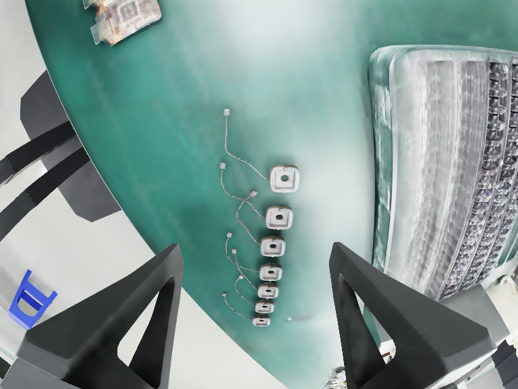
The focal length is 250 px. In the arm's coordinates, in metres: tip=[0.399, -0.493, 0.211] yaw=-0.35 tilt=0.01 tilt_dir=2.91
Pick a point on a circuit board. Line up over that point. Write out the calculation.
Circuit board: pixel (112, 20)
Spot straight below the gripper: (257, 155)
Gap right in the picture ≈ -0.114 m
Gap up in the picture ≈ 0.126 m
Picture right, in the arm's axes = (cos(yaw), sin(yaw)) = (cos(-0.35), sin(-0.35)) = (0.939, -0.343)
Picture up, in the arm's axes = (-sin(yaw), cos(yaw)) = (0.343, 0.939)
Move = gap right · picture right + gap up · picture up = -0.114 · (0.939, -0.343) + 0.126 · (0.343, 0.939) = (-0.064, 0.157) m
Target = tip + move = (0.399, -0.493) + (-0.064, 0.157) = (0.335, -0.336) m
Length of the move = √((-0.064)² + 0.157²) = 0.170 m
Lined up to begin with (within 0.02 m)? 0.170 ≥ 0.02, so no
